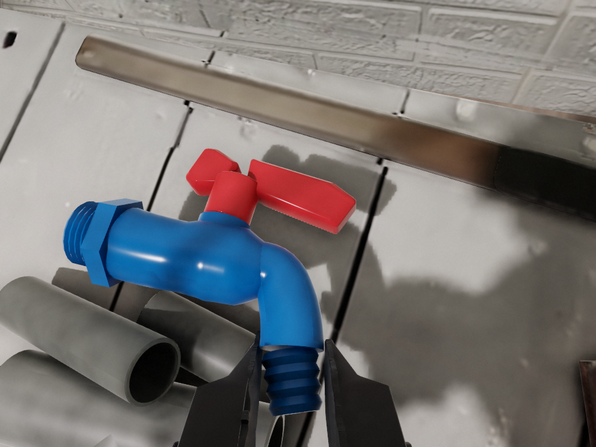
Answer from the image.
Q1. Checking: how far is the blue tap seen at (x=163, y=251) from my camera right now? A rough figure will do. Spell it out.
A1. Fourteen centimetres

Q2. Estimate depth: the long flat blade seen at (x=151, y=65). A rough figure will do. Spell it out.
A2. Twenty-one centimetres

Q3. Say the depth of the point at (x=4, y=89). A rough figure will do. Spell it out.
A3. Twenty-two centimetres

Q4. Depth of the point at (x=161, y=68) from the viewer? A rough figure will do. Spell it out.
A4. Twenty-one centimetres

